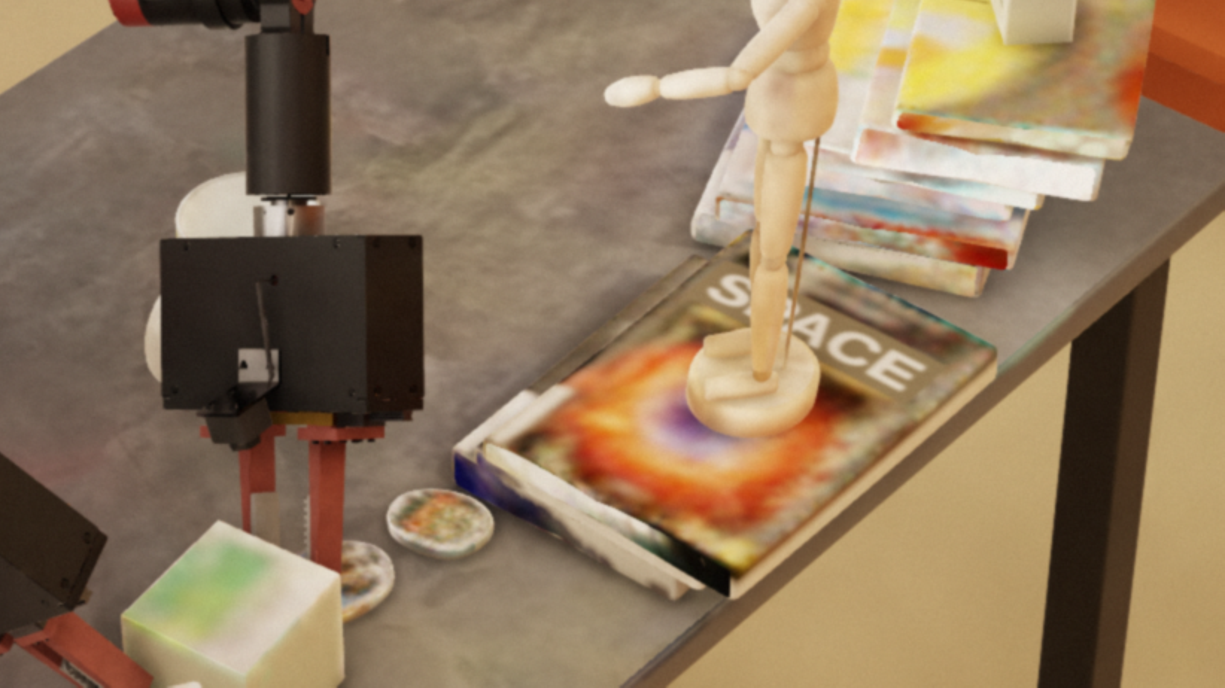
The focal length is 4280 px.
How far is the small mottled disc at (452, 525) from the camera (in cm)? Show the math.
Actual size: about 5.5 cm
Edges: (387, 519), (493, 529)
Size in the image = sqrt((493 - 387)^2 + (529 - 519)^2) = 106 px
Depth = focal length * actual size / size in the image = 4280 * 5.5 / 106 = 222.1 cm
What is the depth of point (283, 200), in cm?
213.9
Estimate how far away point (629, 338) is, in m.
2.28
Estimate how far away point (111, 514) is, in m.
2.24
